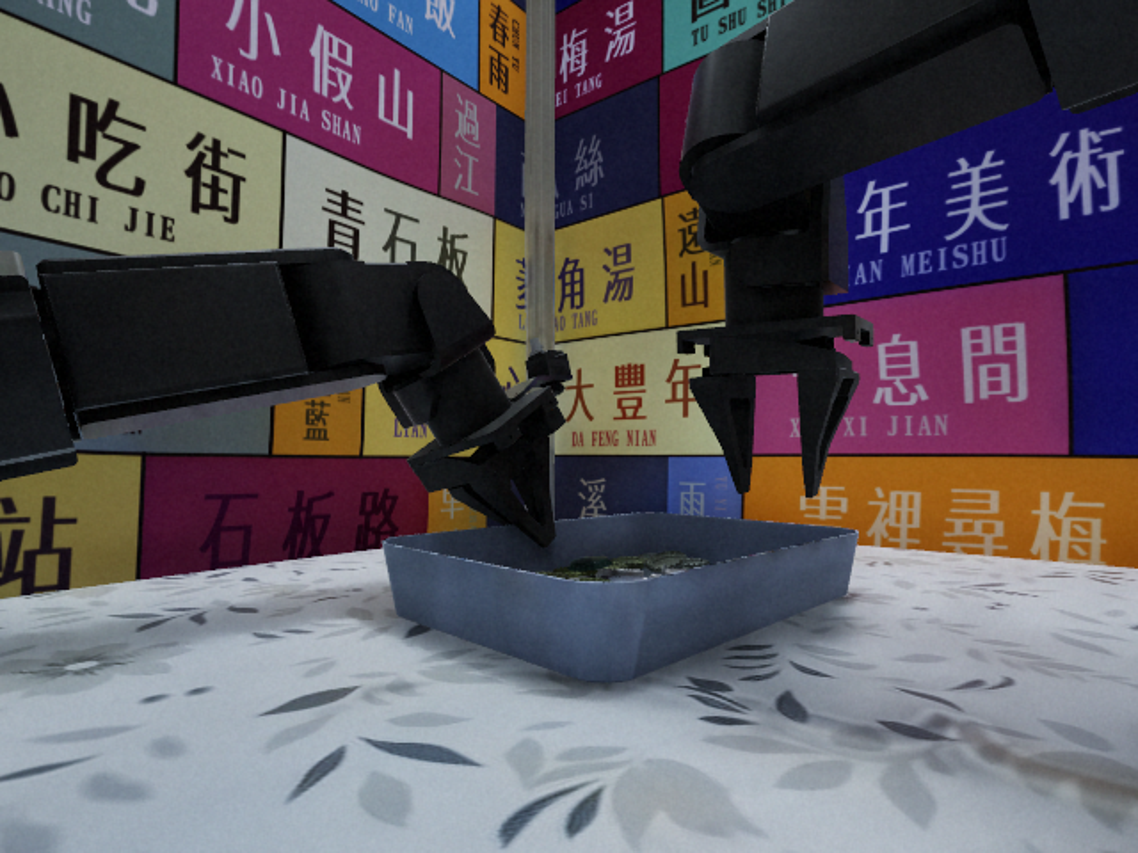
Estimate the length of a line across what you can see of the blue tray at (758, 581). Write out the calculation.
Real size ≈ 26.8 cm
Edge pixels: (405, 619), (851, 575)
Size in the image = √((851 − 405)² + (619 − 575)²) = 448 px
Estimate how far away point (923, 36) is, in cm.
23.7
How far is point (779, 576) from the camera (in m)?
0.33
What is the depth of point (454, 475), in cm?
42.2
